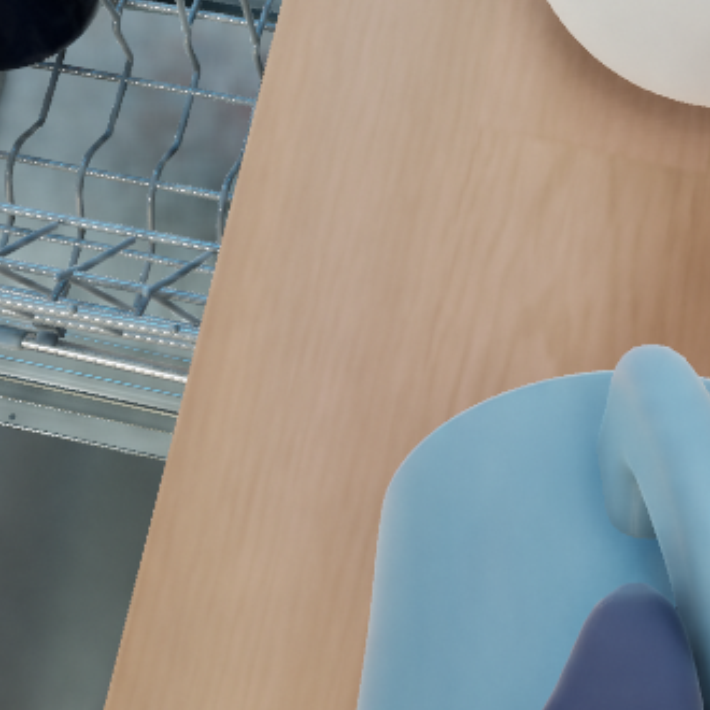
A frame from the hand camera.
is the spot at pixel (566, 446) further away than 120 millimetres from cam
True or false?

true

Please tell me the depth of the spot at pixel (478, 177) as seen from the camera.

Around 27.7 centimetres.

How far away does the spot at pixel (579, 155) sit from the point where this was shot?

The depth is 27.6 centimetres.

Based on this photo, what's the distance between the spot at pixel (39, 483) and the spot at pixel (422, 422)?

The distance is about 97.4 centimetres.

